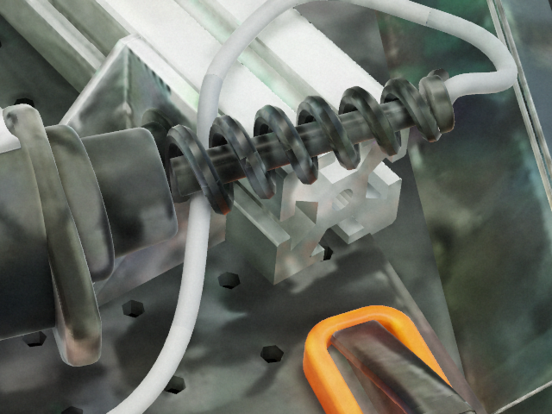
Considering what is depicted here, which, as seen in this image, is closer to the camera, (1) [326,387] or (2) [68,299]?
(2) [68,299]

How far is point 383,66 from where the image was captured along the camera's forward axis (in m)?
0.624

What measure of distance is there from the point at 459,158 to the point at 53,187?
0.479 ft

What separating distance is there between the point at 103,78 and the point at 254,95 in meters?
0.039

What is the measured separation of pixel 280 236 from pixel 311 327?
0.076 feet

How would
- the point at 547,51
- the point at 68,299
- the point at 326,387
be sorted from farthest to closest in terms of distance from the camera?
the point at 547,51 > the point at 326,387 > the point at 68,299

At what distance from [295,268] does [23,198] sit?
97mm

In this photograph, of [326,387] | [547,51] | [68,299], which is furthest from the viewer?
[547,51]

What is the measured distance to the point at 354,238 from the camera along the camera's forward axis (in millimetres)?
557

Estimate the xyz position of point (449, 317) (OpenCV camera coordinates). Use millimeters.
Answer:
(44, 28, 560)

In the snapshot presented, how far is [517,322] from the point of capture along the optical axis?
1.786 feet

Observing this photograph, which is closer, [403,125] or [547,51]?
[403,125]

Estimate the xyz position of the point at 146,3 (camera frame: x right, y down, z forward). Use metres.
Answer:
(-0.033, -0.051, 0.556)

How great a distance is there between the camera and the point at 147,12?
21.80 inches

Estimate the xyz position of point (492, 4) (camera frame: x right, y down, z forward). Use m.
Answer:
(0.059, -0.056, 0.608)

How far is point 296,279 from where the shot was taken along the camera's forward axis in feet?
1.797

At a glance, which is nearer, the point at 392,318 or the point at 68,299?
the point at 68,299

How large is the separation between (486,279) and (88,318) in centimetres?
12.4

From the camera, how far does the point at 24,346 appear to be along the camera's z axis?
0.527m

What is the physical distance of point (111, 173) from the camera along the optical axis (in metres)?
0.490

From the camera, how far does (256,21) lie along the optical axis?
0.544 meters

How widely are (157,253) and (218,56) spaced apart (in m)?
0.050

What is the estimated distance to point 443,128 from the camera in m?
0.505
